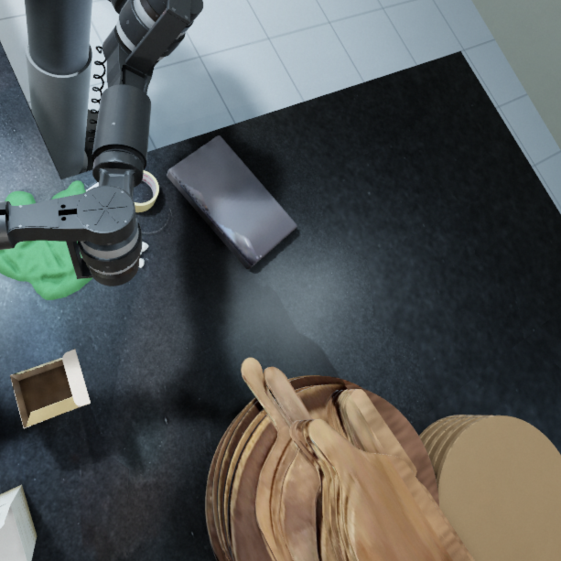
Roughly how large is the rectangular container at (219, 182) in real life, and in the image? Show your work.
True size ≈ 31.4 cm
Edges: (191, 153), (272, 248)
Size in pixels = √((272 − 191)² + (248 − 153)²) = 125 px
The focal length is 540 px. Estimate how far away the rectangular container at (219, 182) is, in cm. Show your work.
Depth = focal length × true size / size in pixels = 540 × 31.4 / 125 = 135.6 cm
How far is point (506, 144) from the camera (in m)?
1.839
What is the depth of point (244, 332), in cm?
131.1
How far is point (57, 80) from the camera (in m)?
1.544
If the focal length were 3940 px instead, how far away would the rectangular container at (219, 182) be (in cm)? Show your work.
Depth = focal length × true size / size in pixels = 3940 × 31.4 / 125 = 989.7 cm
